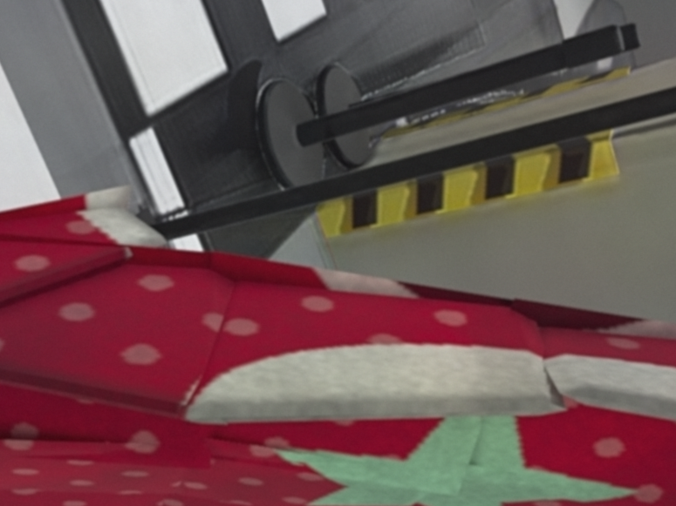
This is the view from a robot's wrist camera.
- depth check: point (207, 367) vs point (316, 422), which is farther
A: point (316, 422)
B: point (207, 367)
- A
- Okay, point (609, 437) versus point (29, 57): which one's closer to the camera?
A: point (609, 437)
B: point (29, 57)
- A
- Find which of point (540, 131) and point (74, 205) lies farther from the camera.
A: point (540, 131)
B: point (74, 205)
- A
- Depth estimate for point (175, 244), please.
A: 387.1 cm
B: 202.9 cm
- B
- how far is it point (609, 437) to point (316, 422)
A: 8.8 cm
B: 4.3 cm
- A
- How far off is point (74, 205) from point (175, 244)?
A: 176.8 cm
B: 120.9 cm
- A
